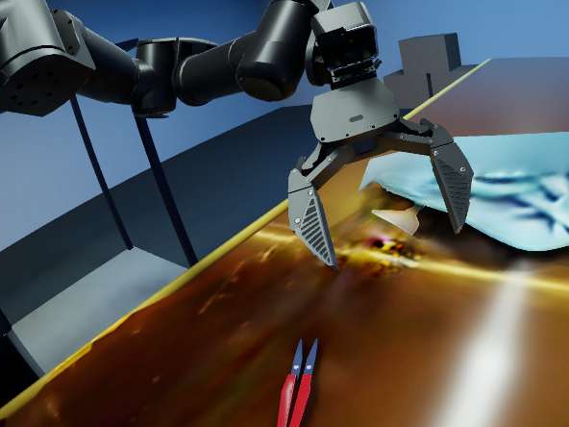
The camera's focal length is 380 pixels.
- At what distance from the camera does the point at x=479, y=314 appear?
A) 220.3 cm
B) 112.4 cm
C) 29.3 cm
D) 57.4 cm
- C)
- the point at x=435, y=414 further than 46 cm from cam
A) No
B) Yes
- A)
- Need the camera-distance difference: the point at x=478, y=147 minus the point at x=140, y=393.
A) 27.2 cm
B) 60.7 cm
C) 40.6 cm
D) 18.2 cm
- D)
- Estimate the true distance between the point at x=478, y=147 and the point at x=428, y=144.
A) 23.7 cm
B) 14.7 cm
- A)
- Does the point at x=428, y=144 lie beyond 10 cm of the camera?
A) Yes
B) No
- A)
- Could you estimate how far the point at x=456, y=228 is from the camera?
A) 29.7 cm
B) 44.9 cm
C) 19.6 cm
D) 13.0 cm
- A)
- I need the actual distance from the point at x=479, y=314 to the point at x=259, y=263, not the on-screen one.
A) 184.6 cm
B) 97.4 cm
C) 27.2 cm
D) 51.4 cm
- C)
